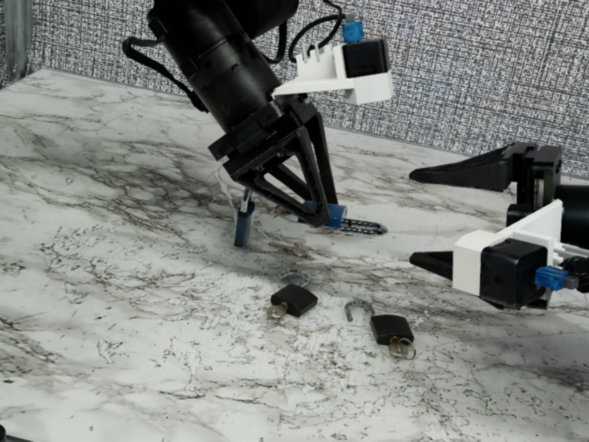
### What distance is the silver key at pixel 404,351 from the camera at? Use centimetres.
around 60.7 centimeters

### What distance is the blue padlock at pixel 248,202 from the camera at? Use centimetres.
around 73.9 centimeters

### What distance is the point at 513,93 from the camera at? Use centimetres.
around 106.8 centimeters

### What distance is the point at 505,268 from the camera at? Use centimetres.
around 40.7 centimeters

### What distance is the point at 569,176 from the camera at? Use centimetres.
around 105.1 centimeters

### What distance is the point at 209,351 from the camera at? Use centimetres.
around 58.1 centimeters

### depth of the point at 484,359
Use centimetres.
around 62.6 centimeters

### Find the depth of the point at 138,97. Use centimetres.
around 107.6 centimeters

